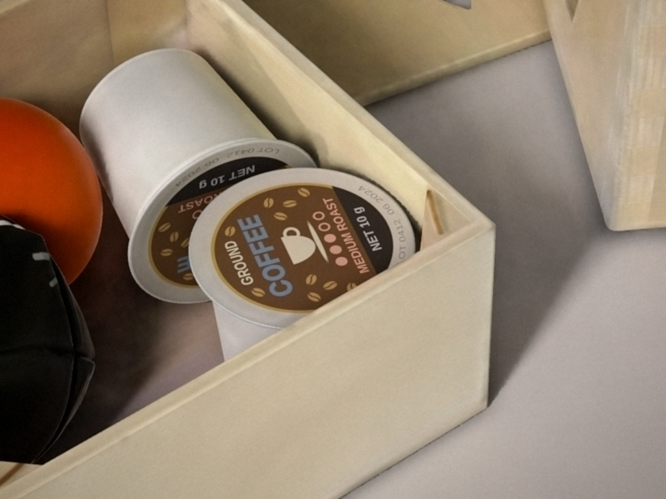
[request] Which has more distance from the camera: pixel (x=514, y=176) or pixel (x=399, y=145)?
[reply] pixel (x=514, y=176)
[request] which is nearer, pixel (x=337, y=64) or pixel (x=67, y=291)
[reply] pixel (x=67, y=291)
[request] is the camera less than 0.9 m away from pixel (x=146, y=314)
True or false?
[reply] true
[request] Find the distance between pixel (x=67, y=291) and pixel (x=337, y=64). Measure in meters.
[reply] 0.137
[request] What's the distance from my viewpoint to pixel (x=485, y=392)? Measure in meters.
[reply] 0.539
